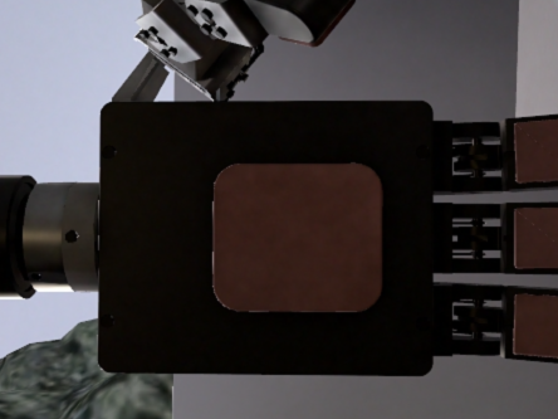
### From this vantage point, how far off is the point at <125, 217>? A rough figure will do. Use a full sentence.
Seen from the camera, the point at <125, 217> lies at a depth of 40 cm.

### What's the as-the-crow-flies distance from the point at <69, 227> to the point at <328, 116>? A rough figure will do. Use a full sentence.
The segment joining the point at <69, 227> and the point at <328, 116> has a length of 11 cm.

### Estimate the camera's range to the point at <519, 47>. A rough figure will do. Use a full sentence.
As far as I can tell, the point at <519, 47> is 165 cm from the camera.

